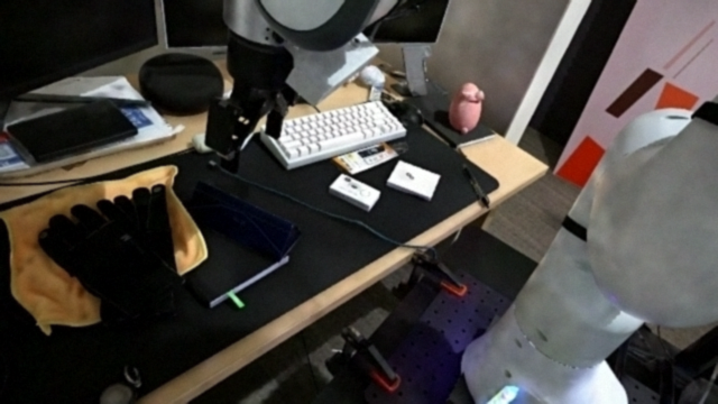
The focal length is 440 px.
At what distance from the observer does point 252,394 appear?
1.268 m

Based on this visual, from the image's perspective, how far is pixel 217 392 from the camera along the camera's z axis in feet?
4.112

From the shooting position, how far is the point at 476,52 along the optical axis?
123.0 centimetres

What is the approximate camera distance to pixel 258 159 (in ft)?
2.843

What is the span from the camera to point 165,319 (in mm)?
581

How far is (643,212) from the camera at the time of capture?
301mm

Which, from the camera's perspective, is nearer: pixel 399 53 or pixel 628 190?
pixel 628 190

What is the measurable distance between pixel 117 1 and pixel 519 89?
95.3 cm

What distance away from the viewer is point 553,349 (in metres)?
0.461

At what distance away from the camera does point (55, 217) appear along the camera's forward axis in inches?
25.19

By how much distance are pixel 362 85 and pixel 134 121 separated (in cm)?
59.3

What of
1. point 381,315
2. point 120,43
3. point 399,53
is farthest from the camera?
point 381,315

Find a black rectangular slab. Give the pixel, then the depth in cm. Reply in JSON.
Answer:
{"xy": [51, 128], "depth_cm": 74.9}

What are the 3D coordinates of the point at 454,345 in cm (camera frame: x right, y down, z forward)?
(14.6, 21.7, 66.0)

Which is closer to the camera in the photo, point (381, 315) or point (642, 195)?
point (642, 195)

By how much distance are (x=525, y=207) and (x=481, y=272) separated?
1.529m

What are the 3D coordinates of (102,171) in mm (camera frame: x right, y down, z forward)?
(-452, -54, 767)

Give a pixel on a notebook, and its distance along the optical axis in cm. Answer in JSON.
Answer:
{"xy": [219, 283], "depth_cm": 62.0}

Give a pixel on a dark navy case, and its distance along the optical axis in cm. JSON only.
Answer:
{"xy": [261, 240], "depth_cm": 66.4}

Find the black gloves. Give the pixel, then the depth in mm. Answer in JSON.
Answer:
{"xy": [137, 250], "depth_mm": 605}

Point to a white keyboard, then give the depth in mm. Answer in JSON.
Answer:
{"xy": [353, 134], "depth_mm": 945}

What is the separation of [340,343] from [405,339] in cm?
84.3
